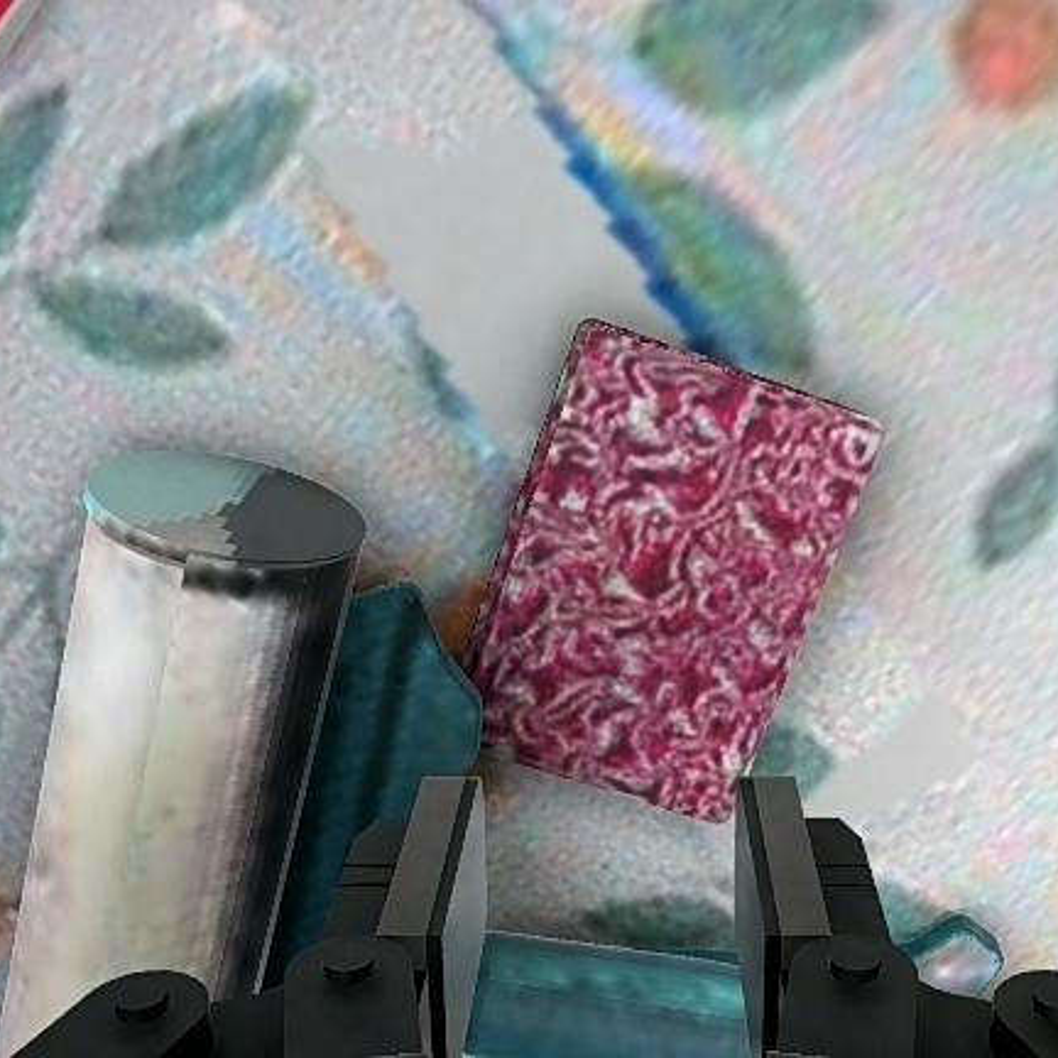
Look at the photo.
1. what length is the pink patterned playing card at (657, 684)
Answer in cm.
8.6 centimetres
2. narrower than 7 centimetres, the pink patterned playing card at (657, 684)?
yes
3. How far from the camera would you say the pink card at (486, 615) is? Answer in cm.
32.4 centimetres
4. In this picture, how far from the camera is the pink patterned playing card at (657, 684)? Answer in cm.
32.5 centimetres
